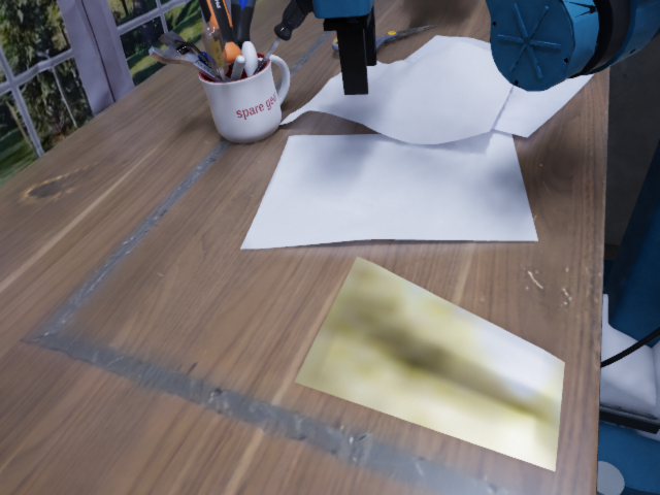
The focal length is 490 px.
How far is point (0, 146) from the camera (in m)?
0.649
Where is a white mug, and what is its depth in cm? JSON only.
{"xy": [252, 116], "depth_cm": 62.9}
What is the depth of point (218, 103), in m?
0.622
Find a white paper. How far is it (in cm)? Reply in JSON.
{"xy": [454, 93], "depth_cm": 65.5}
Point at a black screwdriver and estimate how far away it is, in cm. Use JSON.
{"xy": [289, 23], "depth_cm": 59.4}
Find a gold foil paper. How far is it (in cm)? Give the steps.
Pixel: (413, 337)
Endpoints: (326, 319), (560, 400)
Size in the image = √((560 - 326)² + (400 - 319)²) = 248 px
True size ≈ 18.7 cm
Depth = focal length × true size / size in the image = 490 × 18.7 / 248 = 36.9 cm
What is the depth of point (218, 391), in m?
0.384
